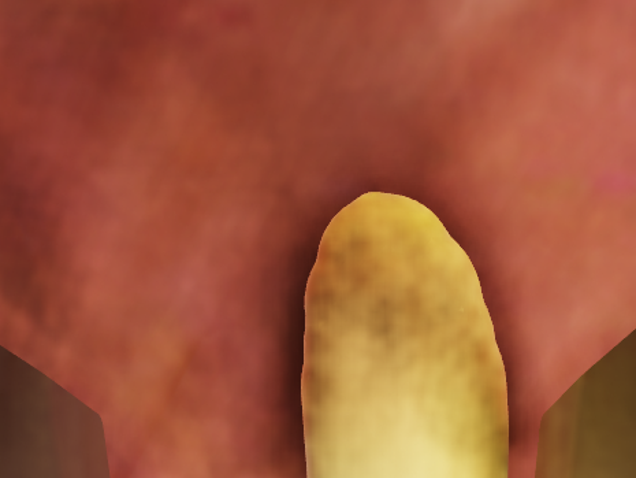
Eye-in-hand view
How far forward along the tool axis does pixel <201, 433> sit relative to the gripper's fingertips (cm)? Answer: 1.6 cm ahead.
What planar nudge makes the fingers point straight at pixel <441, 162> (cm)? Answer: You'd go 1.4 cm to the right and 3.0 cm up.
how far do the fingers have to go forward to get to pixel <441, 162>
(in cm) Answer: Estimated 1.4 cm.
